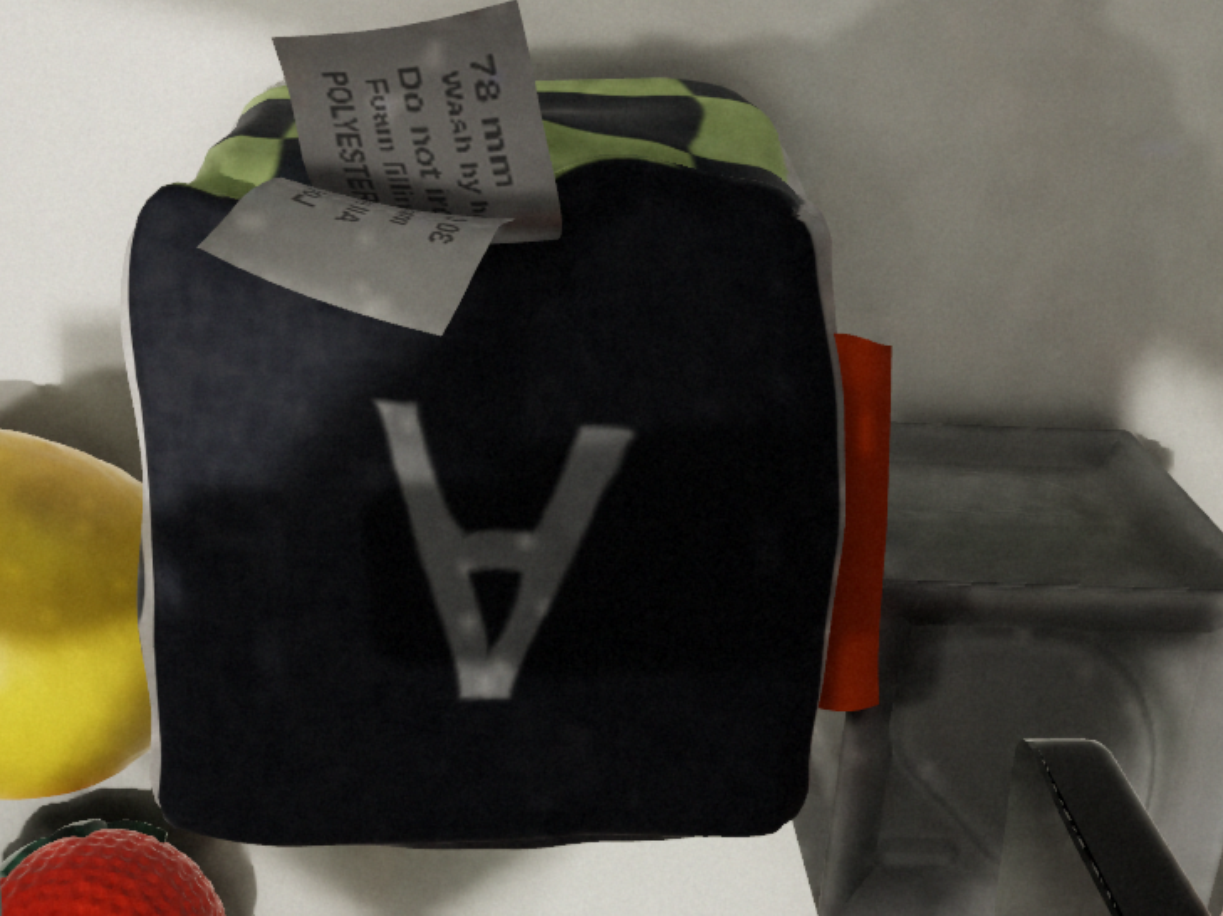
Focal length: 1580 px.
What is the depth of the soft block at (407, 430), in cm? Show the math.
Physical span ~ 8.0 cm
Edges: (139, 445), (890, 404)
Apparent span = sqrt((890 - 139)**2 + (445 - 404)**2) = 752 px
Distance = focal length * physical span / apparent span = 1580 * 8.0 / 752 = 16.8 cm
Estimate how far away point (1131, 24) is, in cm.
22.9
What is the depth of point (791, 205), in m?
0.165
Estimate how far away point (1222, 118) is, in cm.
23.4
